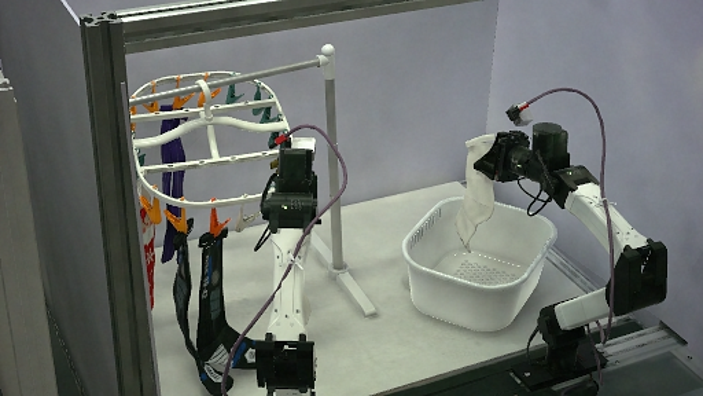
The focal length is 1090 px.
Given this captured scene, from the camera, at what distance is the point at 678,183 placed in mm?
2280

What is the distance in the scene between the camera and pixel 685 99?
2213mm

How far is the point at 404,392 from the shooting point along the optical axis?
2216 mm

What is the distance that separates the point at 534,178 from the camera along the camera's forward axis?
2157 millimetres

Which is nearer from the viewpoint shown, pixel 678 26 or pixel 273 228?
pixel 273 228

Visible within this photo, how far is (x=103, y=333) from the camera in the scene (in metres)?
1.807

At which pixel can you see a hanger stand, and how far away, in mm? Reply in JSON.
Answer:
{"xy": [332, 259], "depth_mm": 2529}

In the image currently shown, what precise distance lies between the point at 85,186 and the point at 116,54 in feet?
1.491

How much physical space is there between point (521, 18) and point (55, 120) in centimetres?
133.0

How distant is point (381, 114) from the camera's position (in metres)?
2.773

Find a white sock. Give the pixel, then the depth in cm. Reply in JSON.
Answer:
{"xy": [482, 204], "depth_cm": 230.9}

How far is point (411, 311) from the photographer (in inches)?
96.08

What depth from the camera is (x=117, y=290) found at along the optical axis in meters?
1.373

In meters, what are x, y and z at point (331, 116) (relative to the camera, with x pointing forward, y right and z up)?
(2.334, -0.043, 0.175)

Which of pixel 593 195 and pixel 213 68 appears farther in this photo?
pixel 213 68

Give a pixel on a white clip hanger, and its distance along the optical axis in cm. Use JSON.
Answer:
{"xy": [206, 118], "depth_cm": 217.8}

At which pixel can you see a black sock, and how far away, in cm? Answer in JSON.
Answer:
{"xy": [210, 377], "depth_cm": 219.0}

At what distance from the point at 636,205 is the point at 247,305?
0.897 m

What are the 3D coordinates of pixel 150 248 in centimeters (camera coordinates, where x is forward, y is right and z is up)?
(219.5, -40.6, -10.1)

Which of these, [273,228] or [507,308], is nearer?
[273,228]

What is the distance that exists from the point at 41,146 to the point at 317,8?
855 millimetres
